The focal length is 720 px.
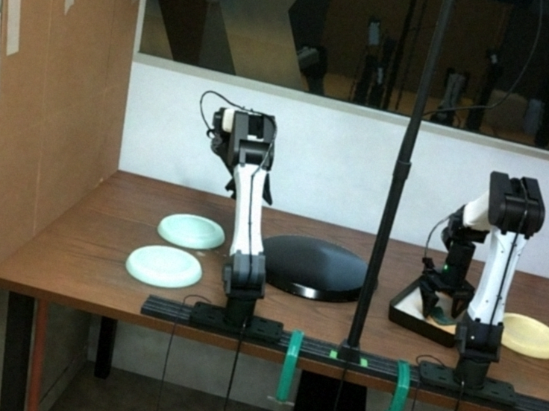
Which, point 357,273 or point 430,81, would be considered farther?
point 357,273

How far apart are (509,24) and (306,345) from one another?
1115mm

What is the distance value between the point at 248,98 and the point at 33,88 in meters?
0.75

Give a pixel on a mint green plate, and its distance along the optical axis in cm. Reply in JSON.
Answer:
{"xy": [156, 270], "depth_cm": 169.9}

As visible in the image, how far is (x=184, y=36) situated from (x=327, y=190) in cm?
64.1

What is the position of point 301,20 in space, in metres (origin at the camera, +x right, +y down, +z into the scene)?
(0.080, -0.543, 2.111)

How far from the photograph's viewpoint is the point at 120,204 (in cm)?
206.8

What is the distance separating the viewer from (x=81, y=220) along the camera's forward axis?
6.285 feet

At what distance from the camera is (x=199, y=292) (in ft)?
5.54

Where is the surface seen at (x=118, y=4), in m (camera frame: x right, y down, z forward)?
(-0.424, -0.549, 1.969)

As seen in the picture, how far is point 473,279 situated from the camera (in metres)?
2.09

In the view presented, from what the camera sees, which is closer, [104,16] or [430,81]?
[430,81]

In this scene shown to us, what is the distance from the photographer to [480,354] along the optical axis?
4.833 feet

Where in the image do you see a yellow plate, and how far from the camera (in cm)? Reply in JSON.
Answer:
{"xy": [526, 329], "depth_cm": 181.1}

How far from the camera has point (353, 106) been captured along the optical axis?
7.005 ft

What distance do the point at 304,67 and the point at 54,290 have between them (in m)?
1.01

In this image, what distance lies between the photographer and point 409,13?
205.6 cm

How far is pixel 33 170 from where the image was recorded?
1.68 meters

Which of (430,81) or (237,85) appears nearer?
(430,81)
